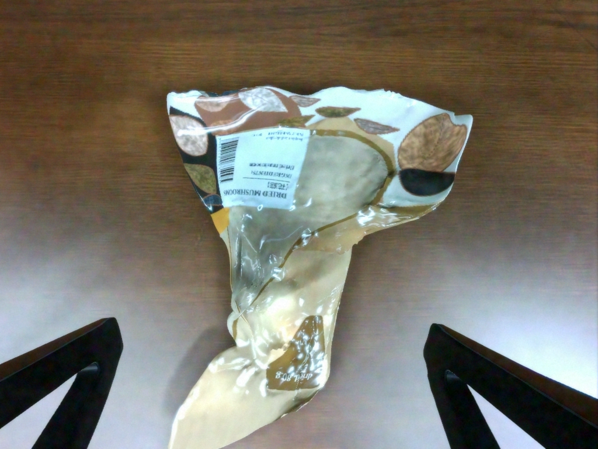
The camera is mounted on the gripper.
Distance (the surface at (353,136), the surface at (109,258)) (centimetres): 15.9
the surface at (181,209) z distance from camera (centimetres): 17.0
nearer item, the surface at (268,130) vs the surface at (34,345): surface at (268,130)
